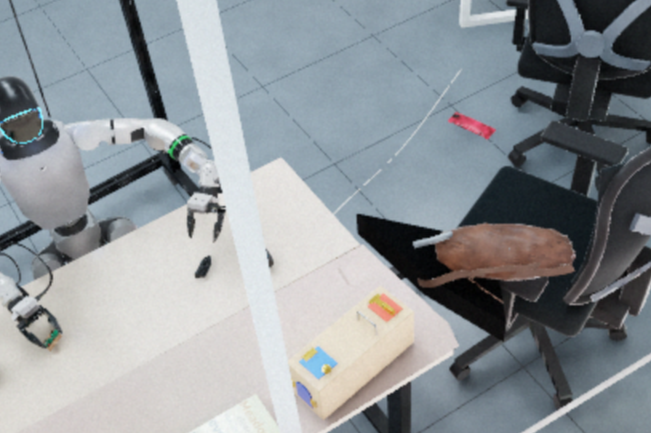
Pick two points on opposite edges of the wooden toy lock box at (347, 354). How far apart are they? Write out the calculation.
Real span ~ 33.1 cm
Endpoints: (297, 397), (405, 305)
Span in pixels = sqrt((405 - 297)**2 + (397 - 305)**2) = 142 px
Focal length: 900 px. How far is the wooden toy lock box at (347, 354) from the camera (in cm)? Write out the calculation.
Depth = focal length * real span / span in pixels = 900 * 33.1 / 142 = 209.8 cm
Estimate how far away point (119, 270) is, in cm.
241.8
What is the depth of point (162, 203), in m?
3.65
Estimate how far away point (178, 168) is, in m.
3.55
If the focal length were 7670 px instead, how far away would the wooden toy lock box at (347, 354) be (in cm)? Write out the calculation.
Depth = focal length * real span / span in pixels = 7670 * 33.1 / 142 = 1787.9 cm
